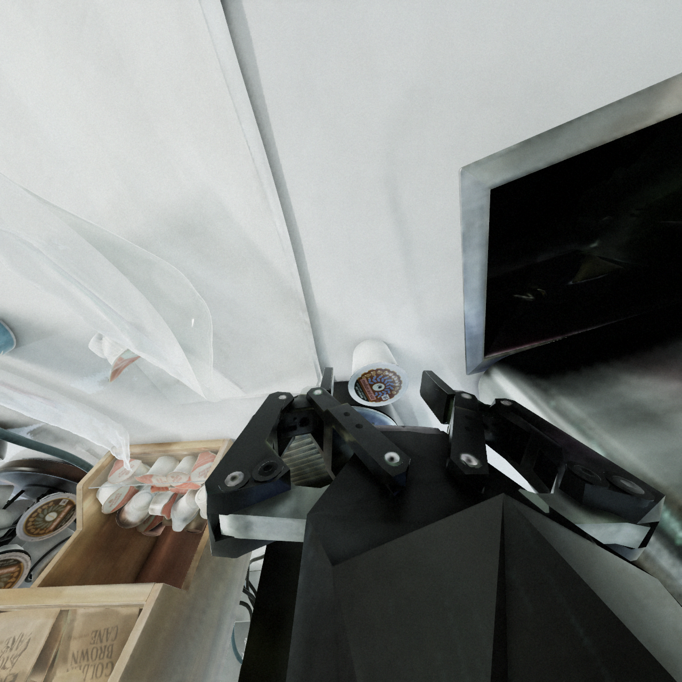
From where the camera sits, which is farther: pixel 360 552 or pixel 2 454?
pixel 2 454

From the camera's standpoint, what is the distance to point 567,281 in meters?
0.29

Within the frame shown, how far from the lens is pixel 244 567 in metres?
0.29

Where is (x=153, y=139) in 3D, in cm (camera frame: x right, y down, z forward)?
(-10.8, -11.6, 11.9)

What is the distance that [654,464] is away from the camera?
11.8 centimetres

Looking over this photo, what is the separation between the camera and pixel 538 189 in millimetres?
383

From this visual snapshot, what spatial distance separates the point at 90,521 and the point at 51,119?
0.40 meters

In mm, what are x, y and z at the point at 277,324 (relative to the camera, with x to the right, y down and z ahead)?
(-57, -15, 186)

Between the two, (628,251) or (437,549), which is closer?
(437,549)

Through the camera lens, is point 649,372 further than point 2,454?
No

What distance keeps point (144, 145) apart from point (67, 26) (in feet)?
0.14

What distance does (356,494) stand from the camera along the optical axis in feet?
0.21

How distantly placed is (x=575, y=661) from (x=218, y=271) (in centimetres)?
20.3

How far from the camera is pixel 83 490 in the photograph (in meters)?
0.25

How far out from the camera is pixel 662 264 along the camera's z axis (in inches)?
10.23

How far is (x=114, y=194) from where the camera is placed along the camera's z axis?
132 millimetres

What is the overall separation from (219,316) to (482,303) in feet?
0.75
